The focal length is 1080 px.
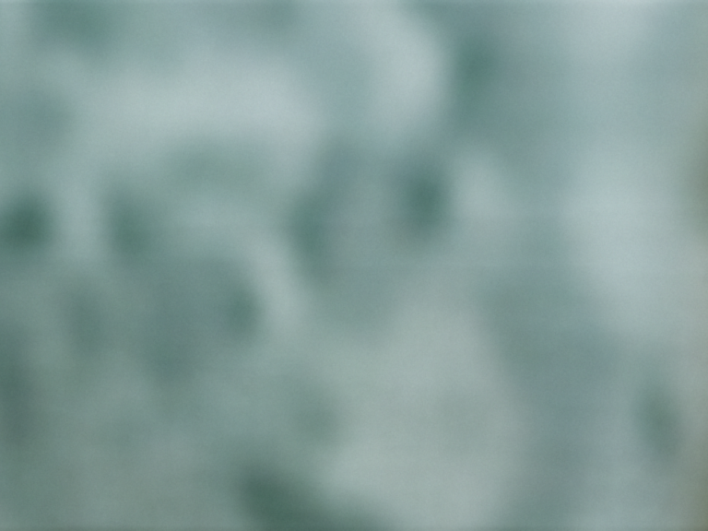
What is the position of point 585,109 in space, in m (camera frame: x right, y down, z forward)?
(0.014, -0.010, 0.067)

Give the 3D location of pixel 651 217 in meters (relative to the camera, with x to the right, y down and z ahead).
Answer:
(0.019, -0.003, 0.068)

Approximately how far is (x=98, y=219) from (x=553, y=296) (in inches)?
1.19

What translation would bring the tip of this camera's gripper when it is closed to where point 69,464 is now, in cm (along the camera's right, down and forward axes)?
(-0.7, 0.6, -0.9)

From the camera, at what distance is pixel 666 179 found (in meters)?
0.068

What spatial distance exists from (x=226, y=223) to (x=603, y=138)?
2.5 centimetres

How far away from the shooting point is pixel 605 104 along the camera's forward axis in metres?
0.067

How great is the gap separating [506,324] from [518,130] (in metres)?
0.012

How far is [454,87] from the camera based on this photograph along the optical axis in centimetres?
6.8

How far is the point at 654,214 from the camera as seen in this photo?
0.223ft

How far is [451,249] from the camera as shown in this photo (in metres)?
0.070

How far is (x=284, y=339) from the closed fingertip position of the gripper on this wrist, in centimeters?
1.4

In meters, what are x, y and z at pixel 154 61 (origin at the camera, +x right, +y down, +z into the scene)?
(-0.013, -0.013, 0.069)

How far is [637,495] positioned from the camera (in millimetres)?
71

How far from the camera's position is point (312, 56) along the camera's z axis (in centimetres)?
6.8

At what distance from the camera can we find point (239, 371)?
0.072m

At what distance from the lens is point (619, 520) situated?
7.1 centimetres

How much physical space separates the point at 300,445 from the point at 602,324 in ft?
0.070
